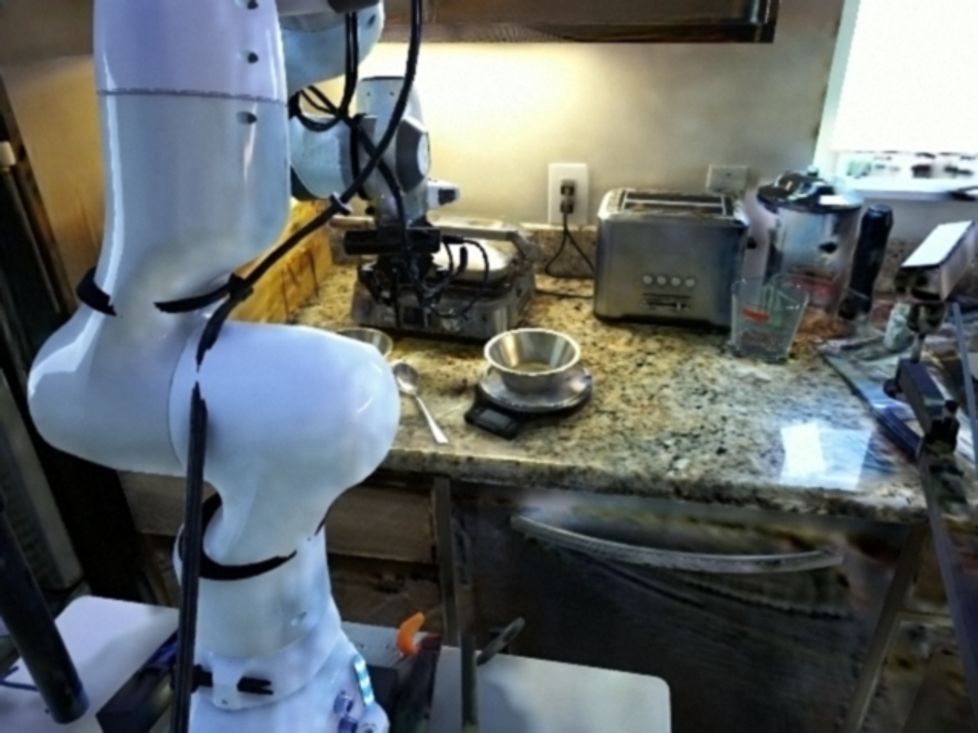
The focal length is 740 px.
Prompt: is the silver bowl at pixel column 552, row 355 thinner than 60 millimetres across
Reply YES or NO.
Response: NO

